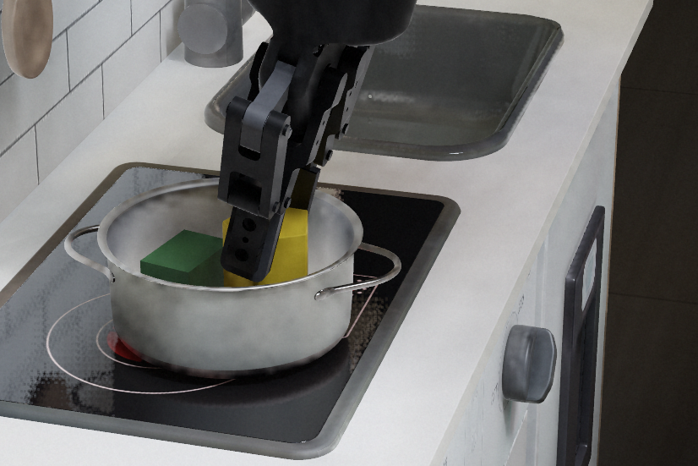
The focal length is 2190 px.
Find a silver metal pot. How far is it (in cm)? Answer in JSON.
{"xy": [200, 348], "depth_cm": 96.9}
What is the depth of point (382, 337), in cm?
102.1
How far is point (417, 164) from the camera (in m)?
1.216
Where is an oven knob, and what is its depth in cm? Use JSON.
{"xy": [538, 348], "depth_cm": 113.3}
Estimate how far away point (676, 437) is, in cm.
203.1
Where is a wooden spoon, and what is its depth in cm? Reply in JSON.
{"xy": [22, 8], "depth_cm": 107.1}
